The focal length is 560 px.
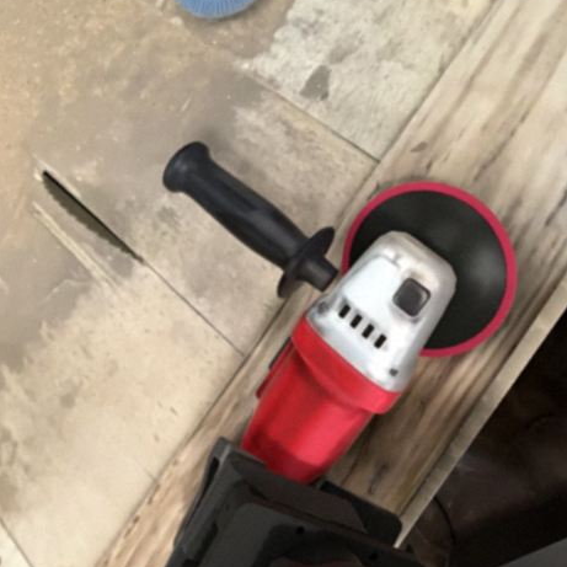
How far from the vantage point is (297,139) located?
1.466 feet

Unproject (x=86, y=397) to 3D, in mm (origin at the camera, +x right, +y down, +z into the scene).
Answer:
(-159, 84, 502)

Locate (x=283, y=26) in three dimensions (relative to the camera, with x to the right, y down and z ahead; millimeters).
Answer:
(0, -227, 455)

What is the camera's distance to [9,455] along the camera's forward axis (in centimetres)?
52.5

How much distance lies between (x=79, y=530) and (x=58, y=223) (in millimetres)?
247

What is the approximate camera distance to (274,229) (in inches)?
12.59

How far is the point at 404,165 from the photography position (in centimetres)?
39.5

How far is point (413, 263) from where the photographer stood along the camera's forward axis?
0.942 feet

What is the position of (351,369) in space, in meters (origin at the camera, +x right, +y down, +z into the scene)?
(0.035, 0.038, 0.293)

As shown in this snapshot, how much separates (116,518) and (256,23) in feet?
1.357

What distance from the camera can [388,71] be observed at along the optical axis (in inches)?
16.60

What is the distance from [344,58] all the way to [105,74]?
238 millimetres

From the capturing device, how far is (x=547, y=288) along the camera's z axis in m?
0.360

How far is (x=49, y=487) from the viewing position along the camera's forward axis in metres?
0.509

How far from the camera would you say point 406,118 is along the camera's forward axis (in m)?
0.416
